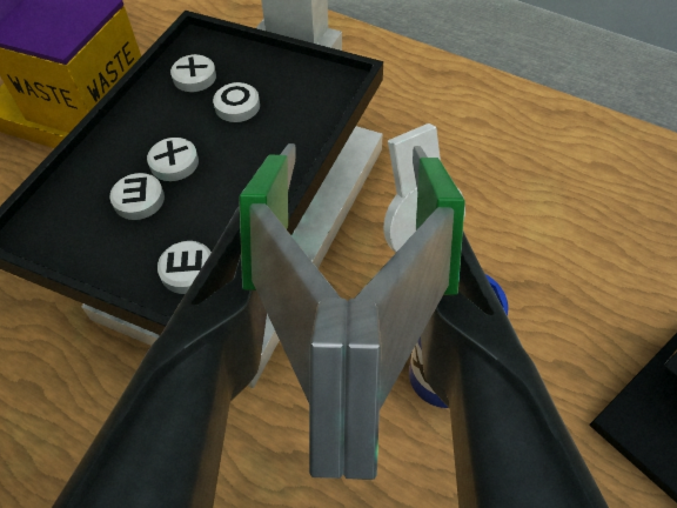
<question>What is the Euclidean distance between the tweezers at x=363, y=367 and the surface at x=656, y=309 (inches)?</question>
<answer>9.7 inches.</answer>
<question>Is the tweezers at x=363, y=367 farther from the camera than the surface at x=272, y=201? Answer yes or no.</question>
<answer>No.</answer>
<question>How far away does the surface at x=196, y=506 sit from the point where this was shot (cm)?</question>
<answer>6.4 centimeters.</answer>
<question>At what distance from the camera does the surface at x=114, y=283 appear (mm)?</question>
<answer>180 millimeters.</answer>
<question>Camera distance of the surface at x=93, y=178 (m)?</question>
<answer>0.204 meters.</answer>
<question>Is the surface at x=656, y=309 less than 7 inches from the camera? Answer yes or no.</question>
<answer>No.</answer>
